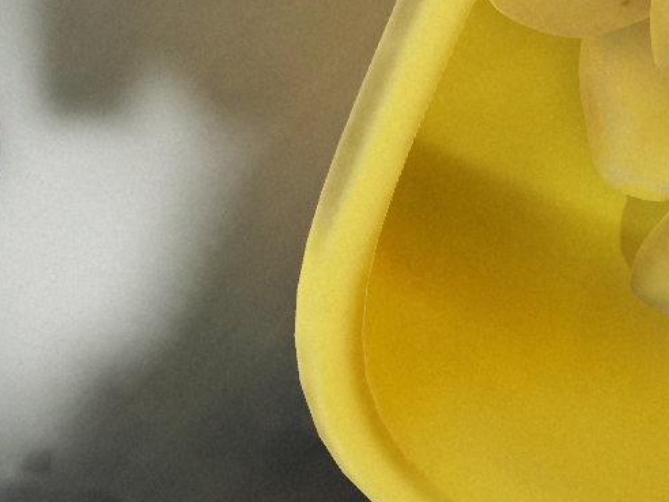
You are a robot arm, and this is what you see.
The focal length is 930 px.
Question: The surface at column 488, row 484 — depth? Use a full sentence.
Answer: The surface at column 488, row 484 sits 14.5 centimetres from the camera.

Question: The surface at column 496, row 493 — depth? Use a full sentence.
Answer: The surface at column 496, row 493 sits 14.4 centimetres from the camera.

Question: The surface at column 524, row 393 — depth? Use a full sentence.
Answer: The surface at column 524, row 393 sits 18.1 centimetres from the camera.

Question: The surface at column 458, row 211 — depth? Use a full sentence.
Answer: The surface at column 458, row 211 sits 21.2 centimetres from the camera.

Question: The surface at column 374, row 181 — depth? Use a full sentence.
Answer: The surface at column 374, row 181 sits 11.1 centimetres from the camera.

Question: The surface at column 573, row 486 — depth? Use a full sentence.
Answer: The surface at column 573, row 486 sits 16.1 centimetres from the camera.

